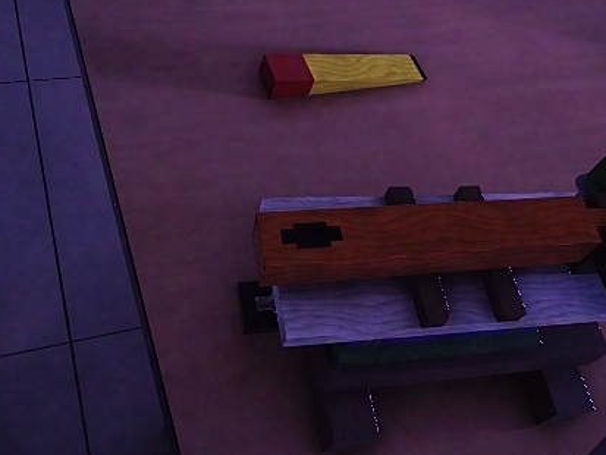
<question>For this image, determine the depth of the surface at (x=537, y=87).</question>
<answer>About 520 mm from the camera.</answer>
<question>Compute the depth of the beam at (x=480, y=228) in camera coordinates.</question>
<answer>Looks like 288 mm.</answer>
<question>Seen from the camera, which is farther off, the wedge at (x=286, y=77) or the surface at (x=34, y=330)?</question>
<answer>The surface at (x=34, y=330), I'd say.</answer>
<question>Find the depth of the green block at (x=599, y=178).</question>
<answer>The camera is 311 mm from the green block at (x=599, y=178).</answer>
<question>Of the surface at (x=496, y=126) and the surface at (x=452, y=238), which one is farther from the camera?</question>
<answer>The surface at (x=496, y=126) lies farther out.</answer>
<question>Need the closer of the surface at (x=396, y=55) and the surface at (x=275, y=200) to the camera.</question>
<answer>The nearer one is the surface at (x=275, y=200).</answer>
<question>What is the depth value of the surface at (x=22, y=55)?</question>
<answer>Around 1370 mm.</answer>
